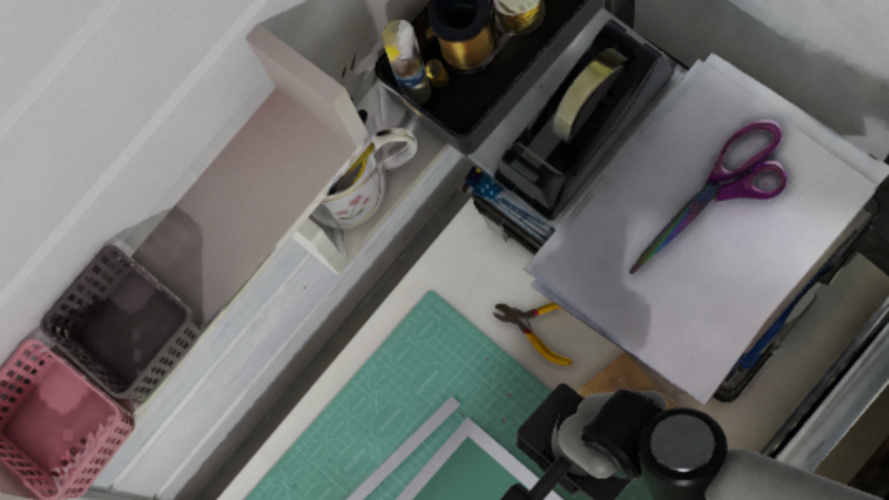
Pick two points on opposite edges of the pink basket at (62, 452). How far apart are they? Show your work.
Physical span ~ 9.4 cm
Edges: (11, 471), (86, 377)
Span in the image = sqrt((86 - 11)**2 + (471 - 377)**2) = 120 px
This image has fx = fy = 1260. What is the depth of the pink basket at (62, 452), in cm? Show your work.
Depth = focal length * physical span / span in the image = 1260 * 9.4 / 120 = 98.7 cm
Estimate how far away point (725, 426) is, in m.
1.37
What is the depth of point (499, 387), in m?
1.42
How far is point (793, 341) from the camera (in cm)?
137.5
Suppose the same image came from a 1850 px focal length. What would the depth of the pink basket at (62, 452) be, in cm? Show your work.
Depth = focal length * physical span / span in the image = 1850 * 9.4 / 120 = 144.9 cm
